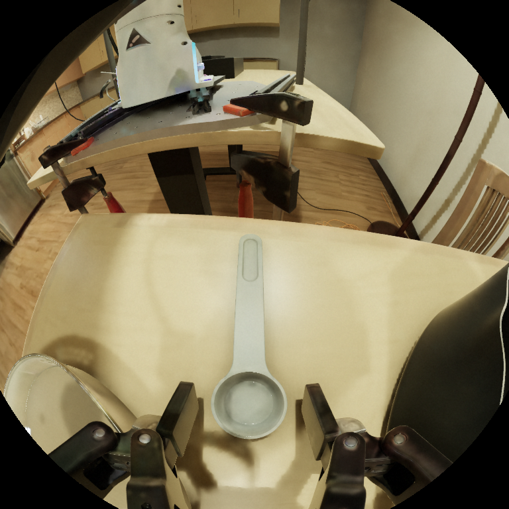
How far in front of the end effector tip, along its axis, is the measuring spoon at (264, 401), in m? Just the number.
0.007
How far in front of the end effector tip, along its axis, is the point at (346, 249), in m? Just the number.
0.077
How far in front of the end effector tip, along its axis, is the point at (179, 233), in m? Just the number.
0.087
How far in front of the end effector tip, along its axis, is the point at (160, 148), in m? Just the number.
0.127
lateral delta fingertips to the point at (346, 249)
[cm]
right 8.5
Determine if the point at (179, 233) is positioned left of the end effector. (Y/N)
Y
